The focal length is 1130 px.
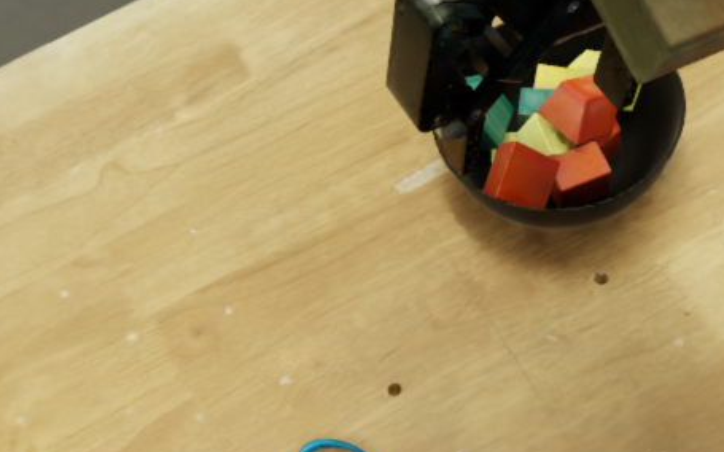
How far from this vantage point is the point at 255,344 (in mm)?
796

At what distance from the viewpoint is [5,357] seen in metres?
0.830

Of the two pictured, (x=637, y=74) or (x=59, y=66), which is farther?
(x=59, y=66)

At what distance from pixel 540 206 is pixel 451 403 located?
0.480 feet

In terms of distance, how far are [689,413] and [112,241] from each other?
1.445ft

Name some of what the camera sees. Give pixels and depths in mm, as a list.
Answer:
- red rectangular block (591, 183): 773 mm
- blue scissors (312, 446): 738 mm

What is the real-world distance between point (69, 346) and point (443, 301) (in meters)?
0.274

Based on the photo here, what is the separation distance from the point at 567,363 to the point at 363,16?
1.166 ft

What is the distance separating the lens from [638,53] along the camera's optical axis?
1.018ft

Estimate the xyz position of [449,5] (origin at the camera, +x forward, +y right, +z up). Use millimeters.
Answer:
(393, 30, 77)

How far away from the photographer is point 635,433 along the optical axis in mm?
712

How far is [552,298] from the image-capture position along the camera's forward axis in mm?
772

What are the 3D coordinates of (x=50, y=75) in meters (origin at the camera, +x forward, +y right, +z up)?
(0.972, -0.267, 0.129)

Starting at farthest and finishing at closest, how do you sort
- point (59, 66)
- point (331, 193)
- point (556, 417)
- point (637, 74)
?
point (59, 66) > point (331, 193) > point (556, 417) > point (637, 74)

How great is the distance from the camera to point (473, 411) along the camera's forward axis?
740 millimetres

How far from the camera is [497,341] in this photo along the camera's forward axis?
30.03 inches

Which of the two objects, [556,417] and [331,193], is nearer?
[556,417]

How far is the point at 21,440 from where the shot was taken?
31.16 inches
